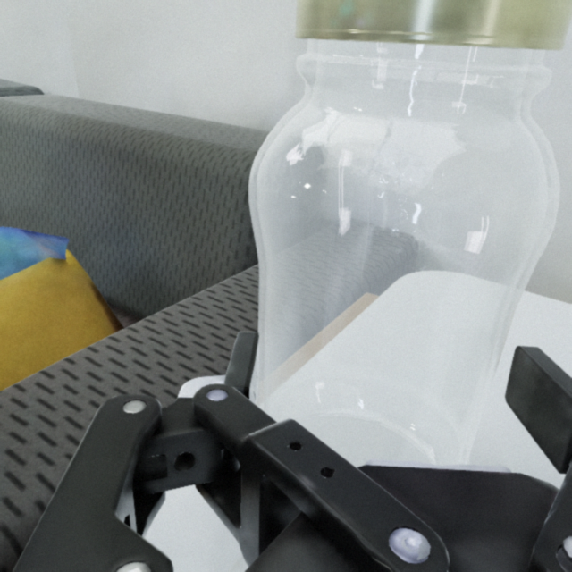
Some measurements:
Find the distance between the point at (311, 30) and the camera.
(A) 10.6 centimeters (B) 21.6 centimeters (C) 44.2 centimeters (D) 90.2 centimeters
(A)
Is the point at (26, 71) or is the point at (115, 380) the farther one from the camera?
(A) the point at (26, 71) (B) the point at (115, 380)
(A)
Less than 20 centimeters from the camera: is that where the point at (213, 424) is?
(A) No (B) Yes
(B)
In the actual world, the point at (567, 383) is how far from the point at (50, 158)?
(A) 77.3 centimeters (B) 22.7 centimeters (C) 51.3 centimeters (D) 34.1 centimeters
(A)
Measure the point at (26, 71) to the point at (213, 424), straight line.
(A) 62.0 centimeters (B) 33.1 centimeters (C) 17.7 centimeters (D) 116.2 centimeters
(D)
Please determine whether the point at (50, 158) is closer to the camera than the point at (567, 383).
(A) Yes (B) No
(B)
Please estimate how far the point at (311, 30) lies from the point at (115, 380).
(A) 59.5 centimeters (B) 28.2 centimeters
(B)
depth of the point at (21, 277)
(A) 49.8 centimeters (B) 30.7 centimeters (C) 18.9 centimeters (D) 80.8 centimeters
(A)
